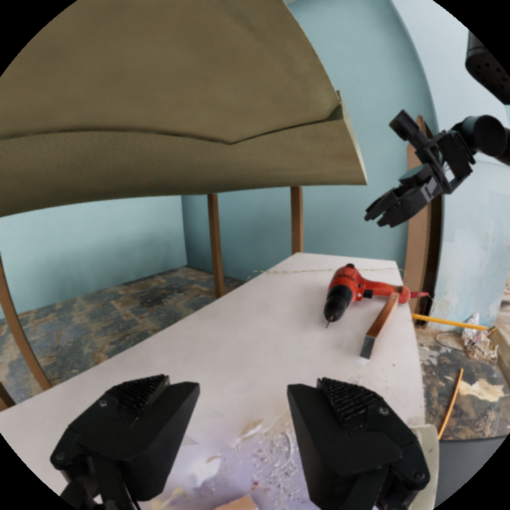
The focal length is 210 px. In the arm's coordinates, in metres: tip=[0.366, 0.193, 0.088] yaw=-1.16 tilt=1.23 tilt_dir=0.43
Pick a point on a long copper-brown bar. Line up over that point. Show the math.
Long copper-brown bar: pixel (383, 317)
Where the gripper would land: (252, 453)
Gap right in the picture ≈ 0.226 m
Gap up in the picture ≈ 0.182 m
Picture right, in the arm's axes = (cos(yaw), sin(yaw)) = (cos(-1.16), sin(-1.16)) = (0.399, -0.917)
Picture up, in the arm's axes = (-sin(yaw), cos(yaw)) = (0.917, 0.399)
Move = gap right * picture right + gap up * picture up = 0.226 * (0.399, -0.917) + 0.182 * (0.917, 0.399) = (0.257, -0.135) m
New position = tip + move = (0.366, 0.193) + (0.257, -0.135) = (0.623, 0.058) m
Length of the move = sqrt(0.257^2 + (-0.135)^2) = 0.290 m
Lined up to begin with (within 0.02 m)? 0.290 >= 0.02, so no
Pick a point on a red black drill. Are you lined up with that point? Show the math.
Red black drill: pixel (338, 290)
Where the gripper would land: (252, 453)
Gap right in the picture ≈ 0.175 m
Gap up in the picture ≈ 0.284 m
Picture right, in the arm's axes = (cos(yaw), sin(yaw)) = (cos(-1.16), sin(-1.16)) = (0.399, -0.917)
Picture up, in the arm's axes = (-sin(yaw), cos(yaw)) = (0.917, 0.399)
Move = gap right * picture right + gap up * picture up = 0.175 * (0.399, -0.917) + 0.284 * (0.917, 0.399) = (0.330, -0.047) m
New position = tip + move = (0.366, 0.193) + (0.330, -0.047) = (0.696, 0.146) m
Length of the move = sqrt(0.330^2 + (-0.047)^2) = 0.333 m
Lined up (within 0.02 m)? 0.333 >= 0.02, so no
